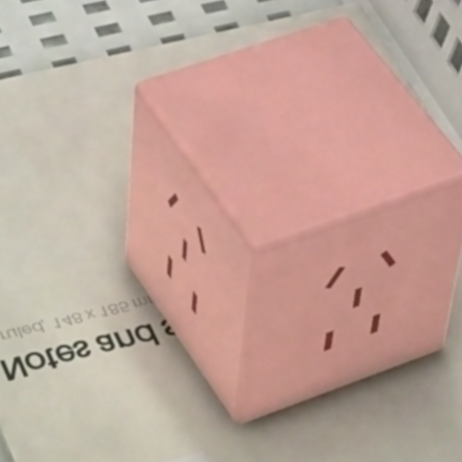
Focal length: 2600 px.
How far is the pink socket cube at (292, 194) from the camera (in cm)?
61.7
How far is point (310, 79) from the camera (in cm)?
60.7
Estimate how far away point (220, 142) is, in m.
0.591
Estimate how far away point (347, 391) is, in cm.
62.1
